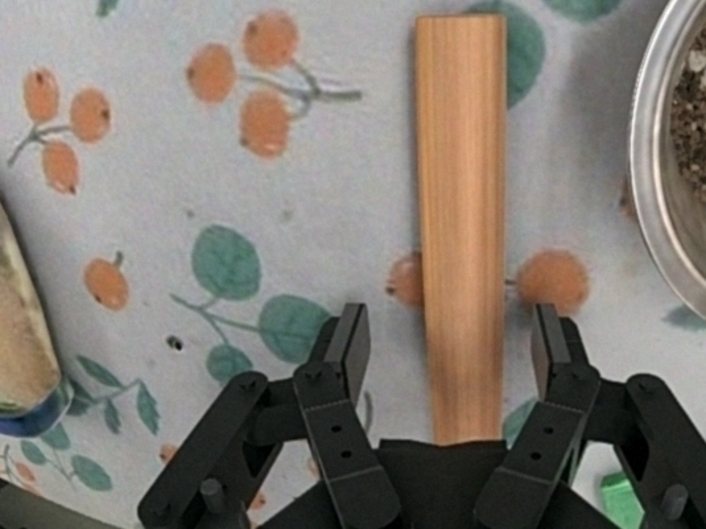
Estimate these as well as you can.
- direct distance the cream mayonnaise bottle at column 1, row 356–the point at column 441, row 304 (centimeters): 19.5
- distance from the point at column 326, row 273 to the point at column 152, row 73 (centimeters): 9.8
- the point at column 383, row 379 camera distance (centimeters): 22.5
- the cream mayonnaise bottle at column 1, row 356 distance from viewpoint (centimeters): 21.8
